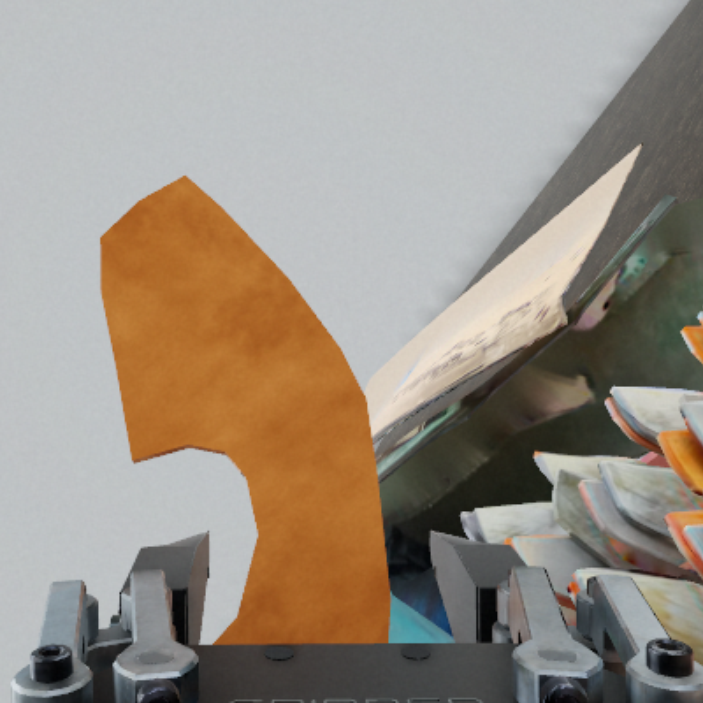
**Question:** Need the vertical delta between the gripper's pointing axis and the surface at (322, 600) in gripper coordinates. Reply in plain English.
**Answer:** In the wrist view, the vertical jog that puts the tool tip in line with the surface at (322, 600) is 1.7 cm down.

